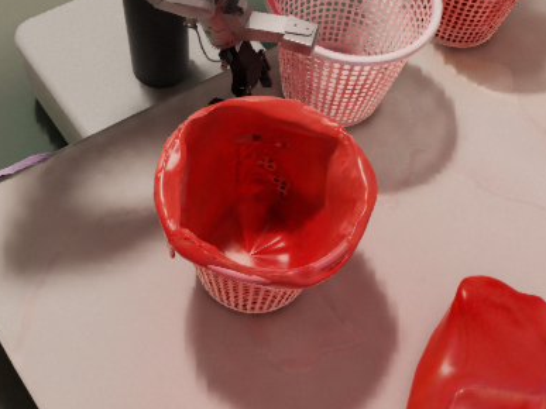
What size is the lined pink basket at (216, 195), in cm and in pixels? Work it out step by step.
Physical size ≈ 30.3 cm
Edges: (185, 121), (336, 272)
Size in the image = √((336 − 185)² + (272 − 121)²) = 214 px
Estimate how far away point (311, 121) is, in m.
1.07
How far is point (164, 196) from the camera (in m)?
0.97
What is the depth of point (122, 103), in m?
1.59
